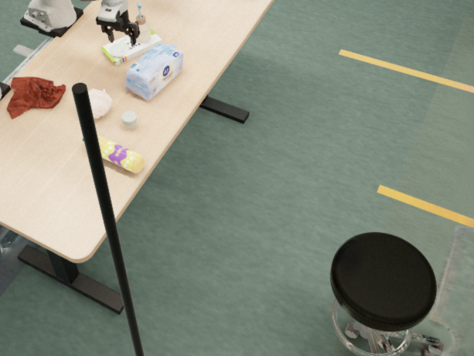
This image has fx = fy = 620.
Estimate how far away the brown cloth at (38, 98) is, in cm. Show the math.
Physical size ≈ 19.4 cm
Edge pixels: (11, 98), (61, 98)
Size in the image = 61 - 11 = 50 px
Distance from the camera = focal length * physical size / size in the image = 620 * 19.4 / 50 = 240.6 cm
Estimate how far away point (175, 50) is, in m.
2.325
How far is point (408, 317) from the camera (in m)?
1.952
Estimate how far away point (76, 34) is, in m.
2.558
